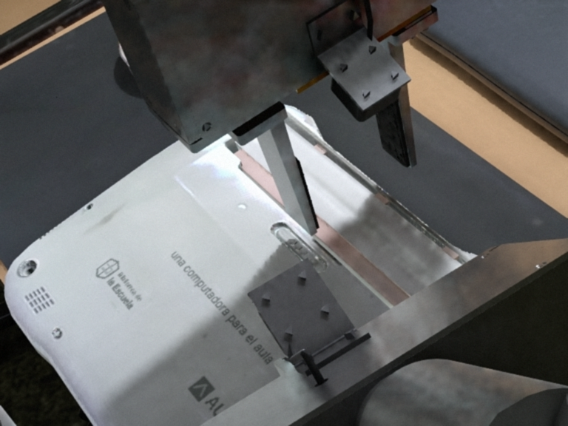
- Roughly how far is the point at (19, 248) from the point at (408, 21) in the actual scene? Tell me briefly.
- Looks like 29.8 centimetres.
- How far is the point at (480, 56) from me, looking through this camera? Tell me briefly.
- Close to 65.5 centimetres.
- Guess how far the point at (278, 112) is from the lens. Tell me briefly.
- Looks like 47.9 centimetres.
- Depth of the point at (561, 380) from the viewer? Answer in a sentence.
- I'd say 33.0 centimetres.
- How far off is the point at (219, 205) from whoever took this picture? Tell me briefly.
- About 60.2 centimetres from the camera.
- is the point at (19, 248) further away than 90 centimetres from cam
- nope
- How far away does the point at (495, 65) sit from the point where this was shot? Answer in a sentence.
- The camera is 64.6 centimetres from the point at (495, 65).
